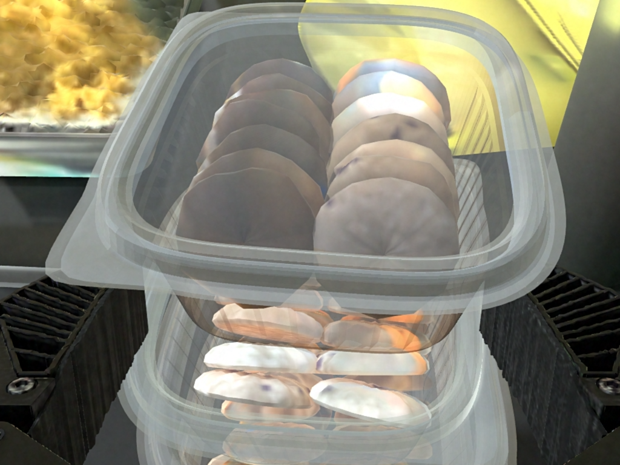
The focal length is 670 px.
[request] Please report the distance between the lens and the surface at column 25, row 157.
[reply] Approximately 49.5 cm.
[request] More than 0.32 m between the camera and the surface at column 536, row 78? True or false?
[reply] True.
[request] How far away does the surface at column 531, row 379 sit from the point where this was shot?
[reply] It's about 15.2 cm away.
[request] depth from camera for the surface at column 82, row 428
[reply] Estimated at 14.1 cm.
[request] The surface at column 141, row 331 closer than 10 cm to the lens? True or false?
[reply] False.
